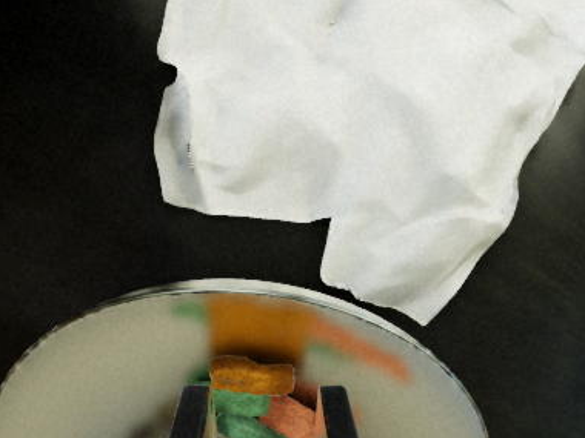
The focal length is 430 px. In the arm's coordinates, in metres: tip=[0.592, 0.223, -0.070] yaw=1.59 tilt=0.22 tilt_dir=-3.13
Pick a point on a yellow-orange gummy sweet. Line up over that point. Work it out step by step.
Yellow-orange gummy sweet: at (248, 374)
Where the gripper would land: (264, 378)
Gap right in the picture ≈ -0.004 m
Gap up in the picture ≈ 0.001 m
Picture right, in the arm's axes = (cos(yaw), sin(yaw)) = (cos(1.59), sin(1.59)) = (-0.019, 1.000)
Picture up, in the arm's axes = (-sin(yaw), cos(yaw)) = (-1.000, -0.019)
Move = gap right * picture right + gap up * picture up = -0.004 * (-0.019, 1.000) + 0.001 * (-1.000, -0.019) = (-0.001, -0.004) m
Target = tip + move = (0.592, 0.223) + (-0.001, -0.004) = (0.591, 0.219) m
Length of the move = sqrt((-0.001)^2 + (-0.004)^2) = 0.004 m
Already lined up (within 0.02 m)? 0.004 < 0.02, so yes
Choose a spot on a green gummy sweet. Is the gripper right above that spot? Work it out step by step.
Green gummy sweet: at (245, 429)
Where the gripper would land: (264, 378)
Gap right in the picture ≈ -0.006 m
Gap up in the picture ≈ -0.021 m
Picture right, in the arm's axes = (cos(yaw), sin(yaw)) = (cos(1.59), sin(1.59)) = (-0.019, 1.000)
Picture up, in the arm's axes = (-sin(yaw), cos(yaw)) = (-1.000, -0.019)
Move = gap right * picture right + gap up * picture up = -0.006 * (-0.019, 1.000) + (-0.021) * (-1.000, -0.019) = (0.021, -0.006) m
Target = tip + move = (0.592, 0.223) + (0.021, -0.006) = (0.613, 0.217) m
Length of the move = sqrt(0.021^2 + (-0.006)^2) = 0.022 m
Lined up (within 0.02 m)? 0.022 >= 0.02, so no
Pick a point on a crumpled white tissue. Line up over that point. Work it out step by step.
Crumpled white tissue: at (394, 6)
Where the gripper would land: (264, 378)
Gap right in the picture ≈ 0.040 m
Gap up in the picture ≈ 0.112 m
Picture right, in the arm's axes = (cos(yaw), sin(yaw)) = (cos(1.59), sin(1.59)) = (-0.019, 1.000)
Picture up, in the arm's axes = (-sin(yaw), cos(yaw)) = (-1.000, -0.019)
Move = gap right * picture right + gap up * picture up = 0.040 * (-0.019, 1.000) + 0.112 * (-1.000, -0.019) = (-0.113, 0.038) m
Target = tip + move = (0.592, 0.223) + (-0.113, 0.038) = (0.479, 0.261) m
Length of the move = sqrt((-0.113)^2 + 0.038^2) = 0.119 m
Already lined up (within 0.02 m)? 0.119 >= 0.02, so no
